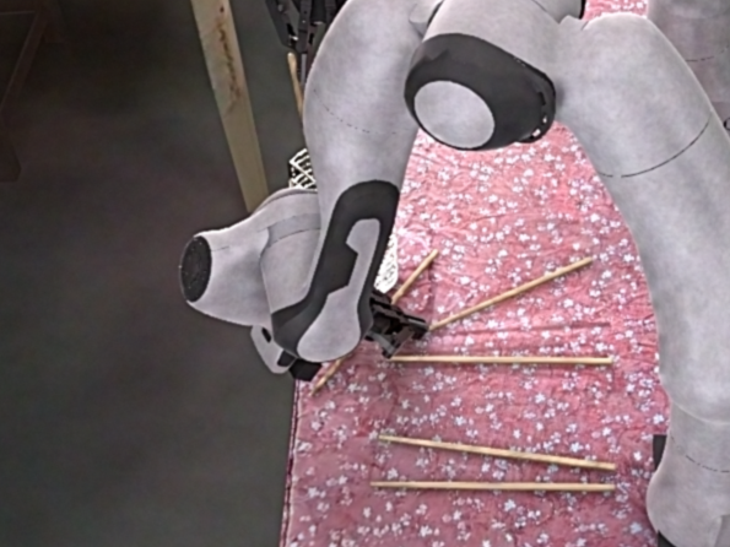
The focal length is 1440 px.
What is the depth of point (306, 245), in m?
1.426
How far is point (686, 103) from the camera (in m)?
1.138
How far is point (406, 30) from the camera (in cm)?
118.6
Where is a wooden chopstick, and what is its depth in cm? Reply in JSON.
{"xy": [504, 487], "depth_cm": 155.7}
